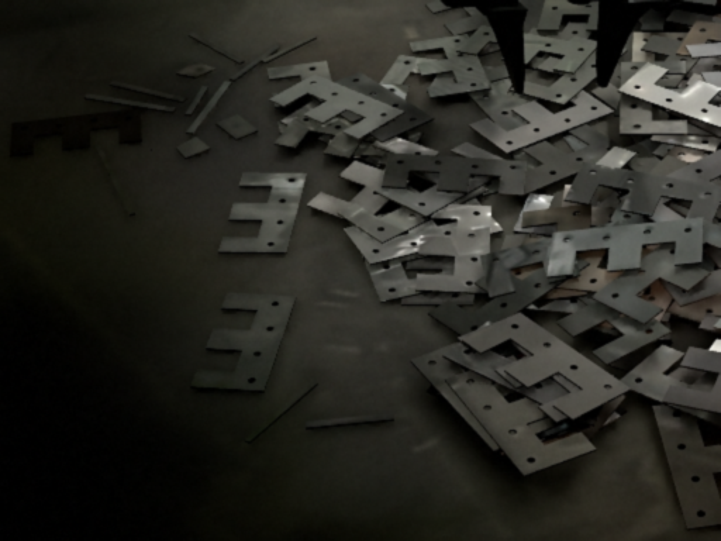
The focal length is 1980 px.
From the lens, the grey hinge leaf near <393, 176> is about 1.44 m away.
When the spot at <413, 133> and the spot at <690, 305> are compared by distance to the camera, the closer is the spot at <690, 305>.
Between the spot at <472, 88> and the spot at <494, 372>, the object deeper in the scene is the spot at <472, 88>.
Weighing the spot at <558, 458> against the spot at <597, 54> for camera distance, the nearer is the spot at <558, 458>.
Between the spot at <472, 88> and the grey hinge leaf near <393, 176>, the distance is 0.15 m.
